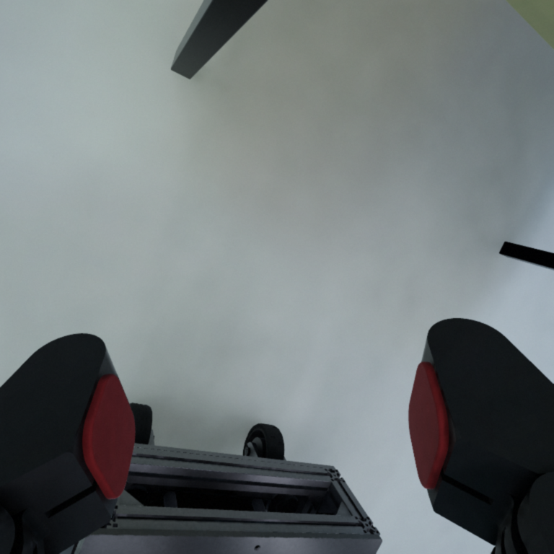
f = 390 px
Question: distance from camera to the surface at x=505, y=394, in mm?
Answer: 108 mm

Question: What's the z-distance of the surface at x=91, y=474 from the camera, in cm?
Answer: 11.0 cm

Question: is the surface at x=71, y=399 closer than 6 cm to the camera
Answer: no

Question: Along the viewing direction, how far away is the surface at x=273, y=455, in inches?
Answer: 36.4 in

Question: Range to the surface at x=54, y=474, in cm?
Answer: 10.1 cm

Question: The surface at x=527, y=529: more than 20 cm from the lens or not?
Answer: no

